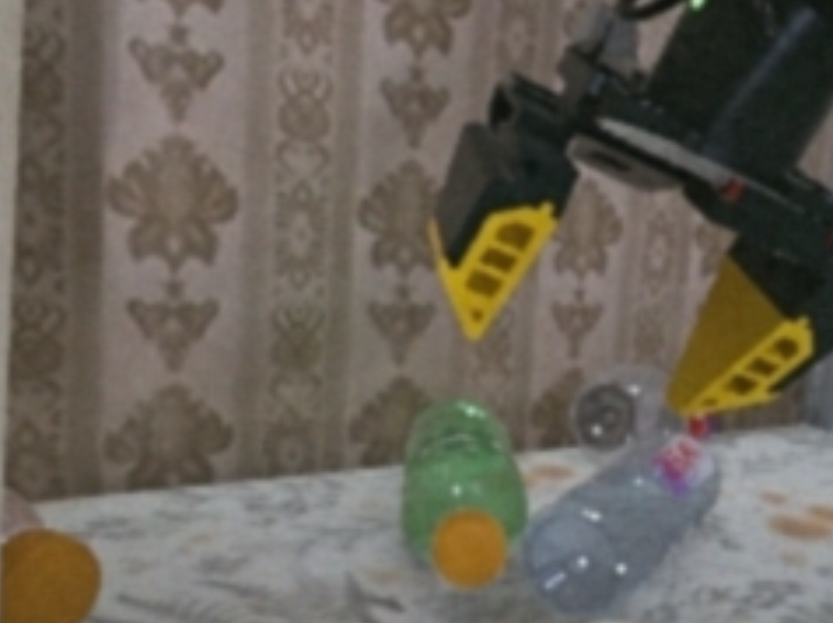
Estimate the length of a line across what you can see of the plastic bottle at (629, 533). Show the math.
Physical size ~ 5.1 cm
Edges: (579, 483), (662, 566)
Size in the image = sqrt((662 - 579)**2 + (566 - 483)**2) = 117 px
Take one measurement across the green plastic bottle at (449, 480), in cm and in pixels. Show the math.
Physical size ~ 5.3 cm
Edges: (403, 487), (517, 472)
Size in the image = sqrt((517 - 403)**2 + (487 - 472)**2) = 115 px
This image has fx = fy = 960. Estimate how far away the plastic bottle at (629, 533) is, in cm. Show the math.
Depth = focal length * physical size / size in the image = 960 * 5.1 / 117 = 41.8 cm
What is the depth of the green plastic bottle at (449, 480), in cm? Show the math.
Depth = focal length * physical size / size in the image = 960 * 5.3 / 115 = 44.2 cm
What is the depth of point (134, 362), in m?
0.530
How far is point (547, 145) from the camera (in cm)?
29.9
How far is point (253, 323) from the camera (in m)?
0.564
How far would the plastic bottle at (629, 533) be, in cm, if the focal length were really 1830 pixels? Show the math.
Depth = focal length * physical size / size in the image = 1830 * 5.1 / 117 = 79.8 cm
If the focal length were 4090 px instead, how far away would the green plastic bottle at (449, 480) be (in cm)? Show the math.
Depth = focal length * physical size / size in the image = 4090 * 5.3 / 115 = 188.5 cm
